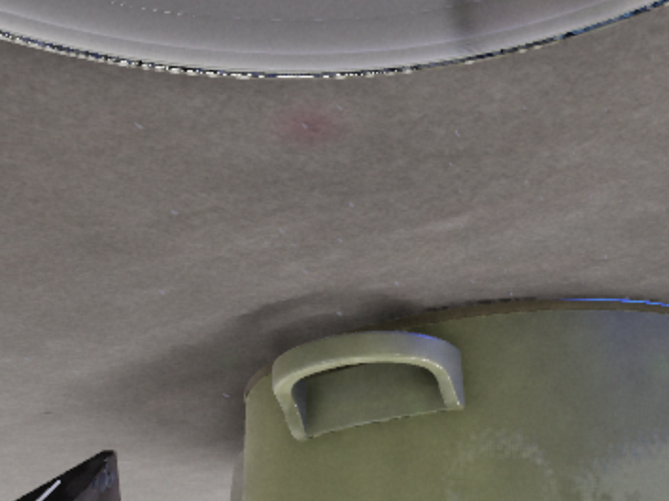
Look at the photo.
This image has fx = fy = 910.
Which is further off, the surface at x=588, y=358 or the surface at x=513, y=131? the surface at x=588, y=358
Measure the green pot at x=543, y=437 to the surface at x=286, y=384, straight line. 9.6 cm
Has the green pot at x=543, y=437 got more than 20 cm of space between it and the camera? yes
Measure how far the surface at x=513, y=131 and the surface at x=53, y=242 are from each other. 14.0 cm
Is it the case that the surface at x=53, y=242 lies farther from the camera than the surface at x=161, y=405? no
what is distance of the surface at x=322, y=352 to the camera 32.2 cm
Estimate the distance that separates the surface at x=588, y=358 and the surface at x=322, y=352. 10.0 cm
